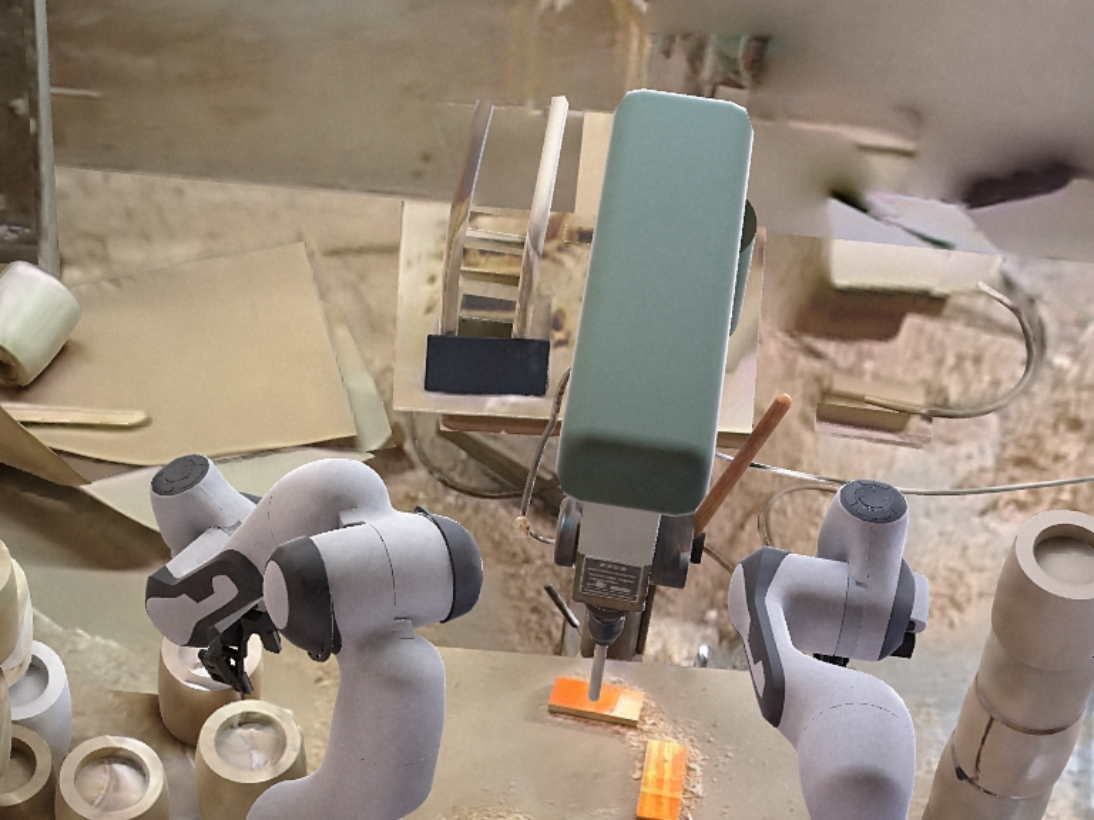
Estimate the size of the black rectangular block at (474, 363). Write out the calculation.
Physical size ≈ 15.8 cm
Endpoints: (426, 362), (548, 367)
Apparent size = √((548 - 426)² + (367 - 362)²) = 122 px
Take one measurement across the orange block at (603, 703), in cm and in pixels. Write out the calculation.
Physical size ≈ 11.0 cm
Endpoints: (551, 693), (640, 710)
Apparent size = √((640 - 551)² + (710 - 693)²) = 91 px
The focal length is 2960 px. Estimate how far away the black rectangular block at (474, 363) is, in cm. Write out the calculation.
Depth = focal length × physical size / apparent size = 2960 × 15.8 / 122 = 383.3 cm
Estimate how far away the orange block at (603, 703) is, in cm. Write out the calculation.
Depth = focal length × physical size / apparent size = 2960 × 11.0 / 91 = 357.8 cm
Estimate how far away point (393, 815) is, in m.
2.918
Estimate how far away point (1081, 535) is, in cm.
325.1
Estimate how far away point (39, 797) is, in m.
3.541
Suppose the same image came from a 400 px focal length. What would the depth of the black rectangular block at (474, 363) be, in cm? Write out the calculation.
Depth = focal length × physical size / apparent size = 400 × 15.8 / 122 = 51.8 cm
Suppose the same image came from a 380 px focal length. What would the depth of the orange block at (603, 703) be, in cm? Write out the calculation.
Depth = focal length × physical size / apparent size = 380 × 11.0 / 91 = 45.9 cm
